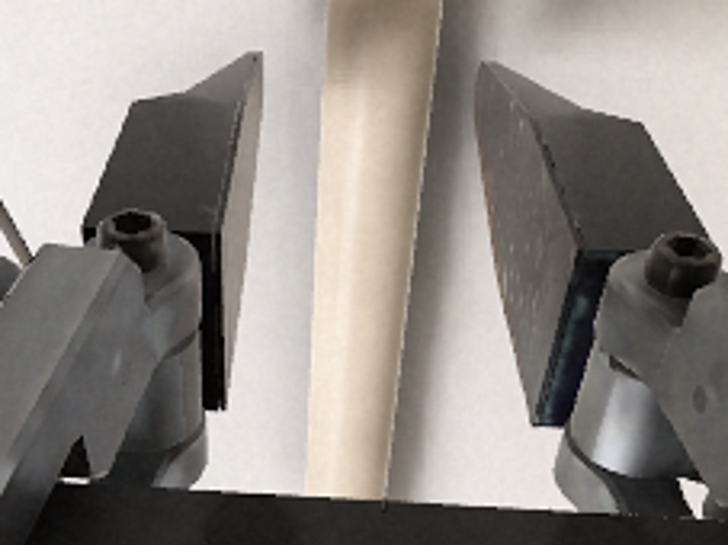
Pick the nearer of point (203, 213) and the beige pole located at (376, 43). Point (203, 213).
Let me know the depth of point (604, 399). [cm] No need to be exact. 8 cm.
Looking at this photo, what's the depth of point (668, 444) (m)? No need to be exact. 0.08 m.
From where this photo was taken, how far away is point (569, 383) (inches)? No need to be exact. 3 in.
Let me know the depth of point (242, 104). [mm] 101 mm.
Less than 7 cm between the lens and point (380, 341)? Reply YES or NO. NO.
